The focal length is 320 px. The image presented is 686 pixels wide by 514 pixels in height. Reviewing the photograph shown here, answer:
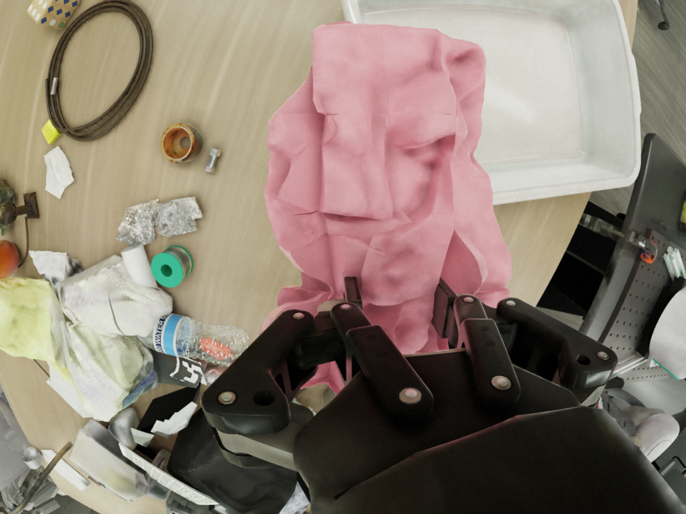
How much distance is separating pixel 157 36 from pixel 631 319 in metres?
0.85

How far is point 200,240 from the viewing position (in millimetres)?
390

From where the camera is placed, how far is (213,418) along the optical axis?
0.07 meters

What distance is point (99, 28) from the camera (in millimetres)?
269

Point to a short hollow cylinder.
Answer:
[177,131]

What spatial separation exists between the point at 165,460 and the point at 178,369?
375 mm

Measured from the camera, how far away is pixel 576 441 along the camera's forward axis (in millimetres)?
31

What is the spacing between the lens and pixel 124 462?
0.46 metres

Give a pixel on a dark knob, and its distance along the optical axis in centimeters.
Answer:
(7, 211), 28.8 centimeters

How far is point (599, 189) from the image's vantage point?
27.7 centimetres

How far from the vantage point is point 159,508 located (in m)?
0.72

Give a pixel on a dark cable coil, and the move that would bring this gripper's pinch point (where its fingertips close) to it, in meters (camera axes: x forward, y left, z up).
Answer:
(52,89), offset (0.106, 0.457, 0.265)

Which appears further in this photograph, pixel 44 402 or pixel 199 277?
pixel 44 402

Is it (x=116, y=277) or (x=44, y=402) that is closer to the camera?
(x=116, y=277)

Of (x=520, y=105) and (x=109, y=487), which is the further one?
(x=109, y=487)

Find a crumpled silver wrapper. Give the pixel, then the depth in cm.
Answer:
(172, 215), 37.1 cm

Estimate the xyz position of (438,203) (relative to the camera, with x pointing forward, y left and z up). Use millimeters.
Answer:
(162, -51, 28)

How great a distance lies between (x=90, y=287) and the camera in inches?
13.72

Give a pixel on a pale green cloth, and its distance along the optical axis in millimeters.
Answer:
(103, 391), 363 millimeters

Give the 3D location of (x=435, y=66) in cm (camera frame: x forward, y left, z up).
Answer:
(15.4, -5.4, 11.0)

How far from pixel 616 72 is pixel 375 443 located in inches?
18.66

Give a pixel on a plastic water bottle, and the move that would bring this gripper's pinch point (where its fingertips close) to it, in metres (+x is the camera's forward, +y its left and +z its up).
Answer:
(187,338), offset (0.212, 0.236, -0.095)

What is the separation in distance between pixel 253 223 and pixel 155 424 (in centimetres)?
37.3
